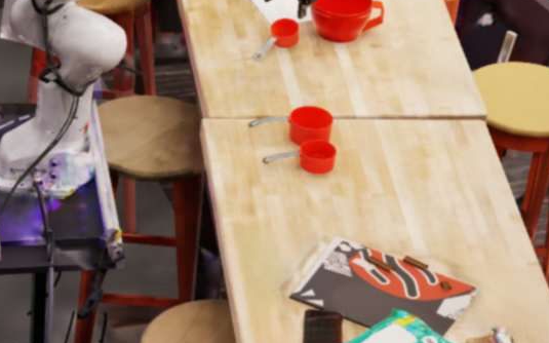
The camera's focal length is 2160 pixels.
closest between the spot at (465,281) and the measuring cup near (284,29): the spot at (465,281)
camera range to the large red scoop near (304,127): 4.42 m
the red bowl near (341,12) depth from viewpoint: 4.78 m
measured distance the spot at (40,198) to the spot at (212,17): 0.65 m
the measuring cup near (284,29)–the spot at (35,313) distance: 0.82 m
